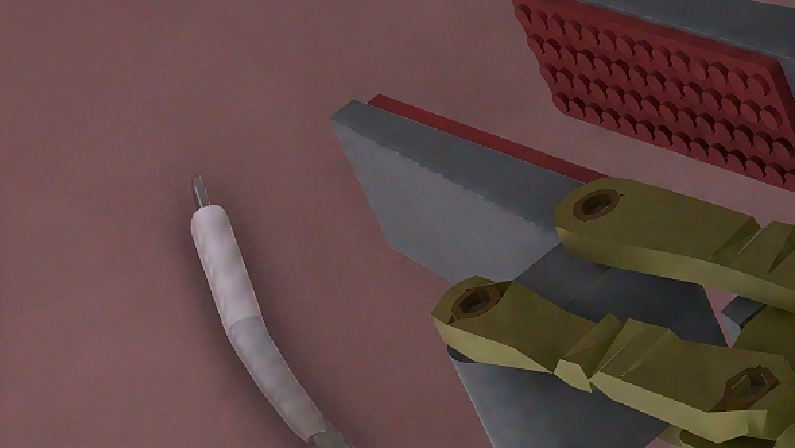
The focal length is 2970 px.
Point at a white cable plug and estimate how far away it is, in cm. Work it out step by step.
Pixel: (253, 336)
Opposite edges: (196, 210), (306, 442)
Apparent size = √((306 − 196)² + (442 − 210)²) = 257 px
True size ≈ 4.1 cm
Depth = focal length × true size / apparent size = 2970 × 4.1 / 257 = 47.4 cm
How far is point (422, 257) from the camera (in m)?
0.408
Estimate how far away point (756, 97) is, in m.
0.383
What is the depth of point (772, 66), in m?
0.377
